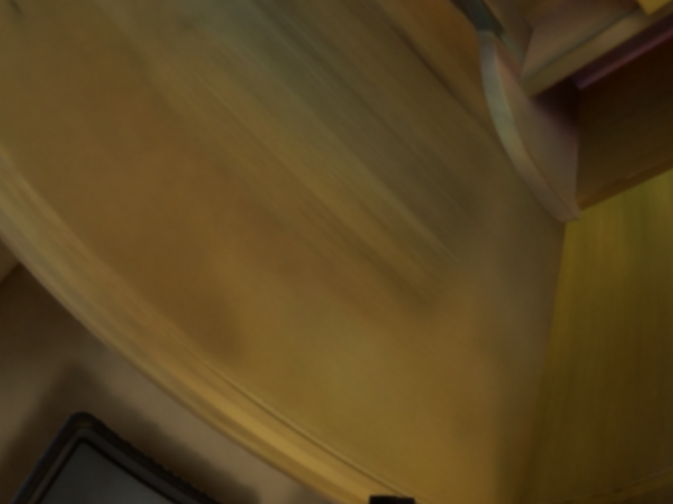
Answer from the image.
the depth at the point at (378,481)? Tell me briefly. Looks like 0.201 m.
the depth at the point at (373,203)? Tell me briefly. Looks like 0.254 m.
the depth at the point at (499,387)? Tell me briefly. Looks like 0.266 m.
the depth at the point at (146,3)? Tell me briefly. Looks like 0.203 m.
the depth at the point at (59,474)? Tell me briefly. Looks like 0.248 m.
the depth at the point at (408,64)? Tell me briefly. Looks like 0.319 m.
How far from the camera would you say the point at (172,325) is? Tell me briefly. Estimated at 0.172 m.
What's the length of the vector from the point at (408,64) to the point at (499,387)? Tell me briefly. Around 0.237 m.
